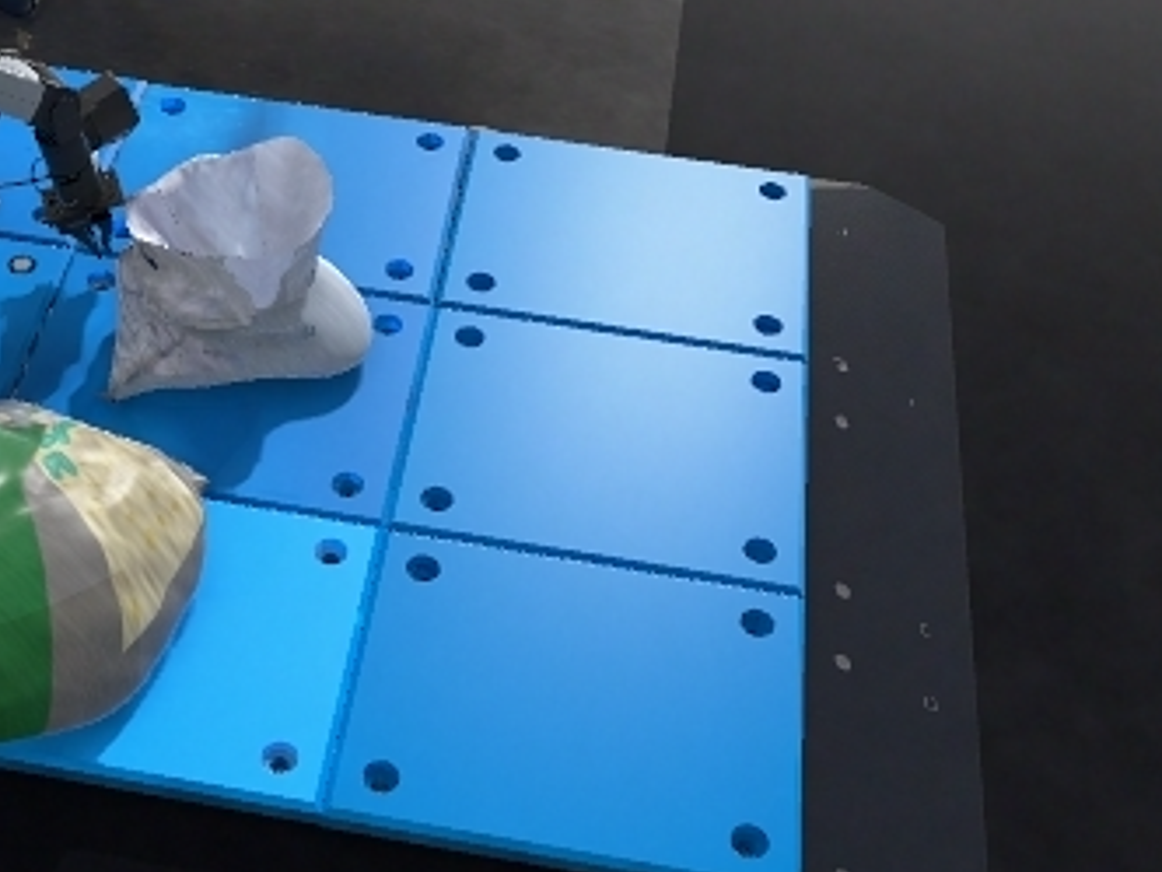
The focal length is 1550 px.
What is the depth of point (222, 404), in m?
1.959
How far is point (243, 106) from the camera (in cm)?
232.7
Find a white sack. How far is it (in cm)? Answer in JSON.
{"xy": [250, 299], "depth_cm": 189.5}
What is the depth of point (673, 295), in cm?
211.2
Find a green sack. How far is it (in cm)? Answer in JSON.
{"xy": [22, 513], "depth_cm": 159.3}
